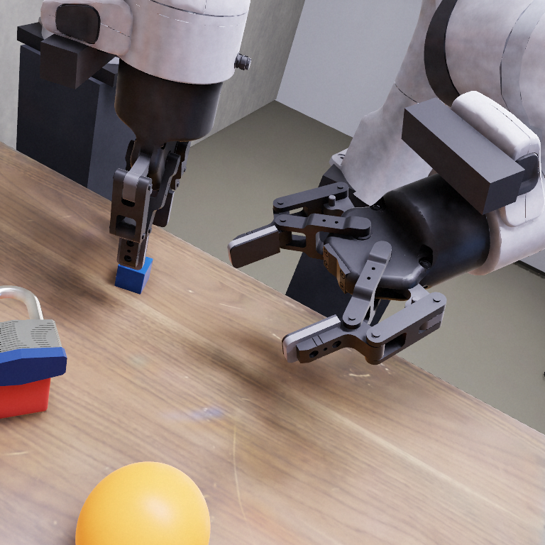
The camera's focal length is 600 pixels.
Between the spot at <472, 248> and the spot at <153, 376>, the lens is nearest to the spot at <472, 248>.
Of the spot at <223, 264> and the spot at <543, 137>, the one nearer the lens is the spot at <543, 137>.
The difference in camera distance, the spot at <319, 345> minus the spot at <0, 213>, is -21 cm.
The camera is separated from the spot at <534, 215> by 40 cm.
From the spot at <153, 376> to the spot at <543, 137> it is 34 cm.
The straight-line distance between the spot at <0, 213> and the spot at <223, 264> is 22 cm.
